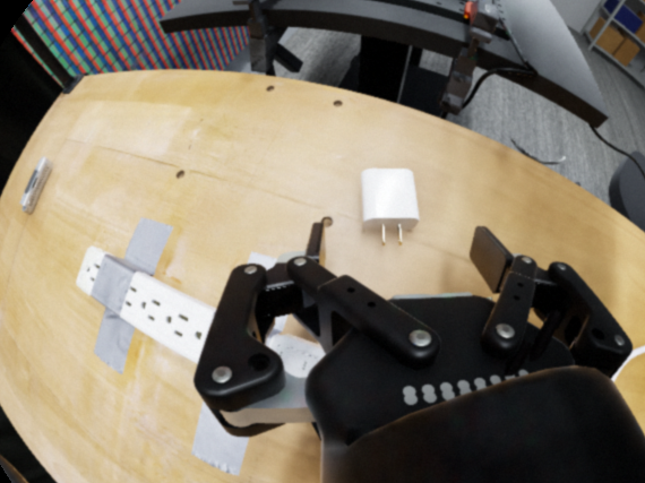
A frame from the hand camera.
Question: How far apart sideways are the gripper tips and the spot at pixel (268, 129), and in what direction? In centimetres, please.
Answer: 11 cm left

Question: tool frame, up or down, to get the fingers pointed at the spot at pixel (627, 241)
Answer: down

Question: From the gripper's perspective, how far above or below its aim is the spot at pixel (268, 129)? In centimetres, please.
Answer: 5 cm up

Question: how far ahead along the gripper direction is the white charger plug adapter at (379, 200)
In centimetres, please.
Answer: 4 cm

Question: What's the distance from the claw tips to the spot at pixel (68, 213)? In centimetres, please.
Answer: 39 cm

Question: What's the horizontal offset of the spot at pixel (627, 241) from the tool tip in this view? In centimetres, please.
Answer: 32 cm right

